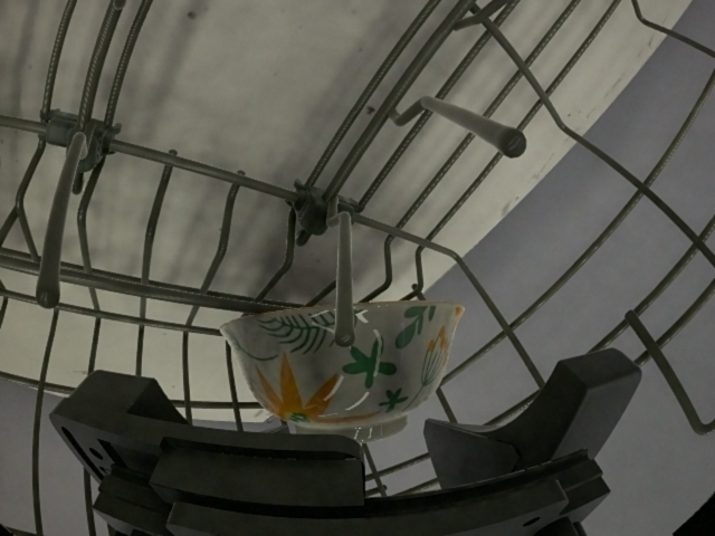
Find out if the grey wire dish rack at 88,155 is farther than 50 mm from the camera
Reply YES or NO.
YES
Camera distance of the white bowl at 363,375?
I'd say 101 mm.
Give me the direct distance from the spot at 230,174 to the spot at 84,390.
That's roughly 90 mm.
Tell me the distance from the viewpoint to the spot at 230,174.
That's 107 mm.
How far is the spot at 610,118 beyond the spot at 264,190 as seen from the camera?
Estimated 80 mm.
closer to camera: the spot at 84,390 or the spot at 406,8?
It's the spot at 84,390.
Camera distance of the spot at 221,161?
It's 139 mm away.
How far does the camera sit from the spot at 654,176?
It's 97 mm away.
